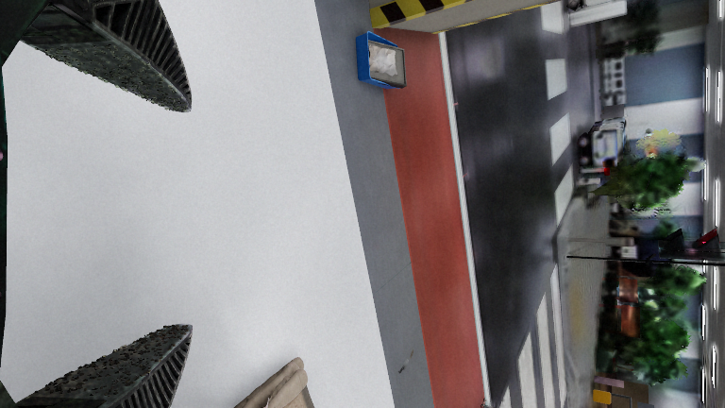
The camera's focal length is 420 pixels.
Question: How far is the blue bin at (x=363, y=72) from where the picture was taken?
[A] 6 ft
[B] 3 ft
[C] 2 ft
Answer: [A] 6 ft

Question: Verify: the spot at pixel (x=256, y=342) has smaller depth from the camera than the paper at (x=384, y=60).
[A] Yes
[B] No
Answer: [A] Yes

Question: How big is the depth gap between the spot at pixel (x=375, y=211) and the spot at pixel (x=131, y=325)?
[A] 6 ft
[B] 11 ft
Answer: [A] 6 ft

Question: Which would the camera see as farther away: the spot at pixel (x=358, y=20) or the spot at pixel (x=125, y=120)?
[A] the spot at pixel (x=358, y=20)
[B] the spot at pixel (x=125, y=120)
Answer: [A] the spot at pixel (x=358, y=20)

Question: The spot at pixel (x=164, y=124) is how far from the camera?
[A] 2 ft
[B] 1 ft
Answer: [B] 1 ft

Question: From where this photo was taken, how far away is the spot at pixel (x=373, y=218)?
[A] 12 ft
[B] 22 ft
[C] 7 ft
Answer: [C] 7 ft

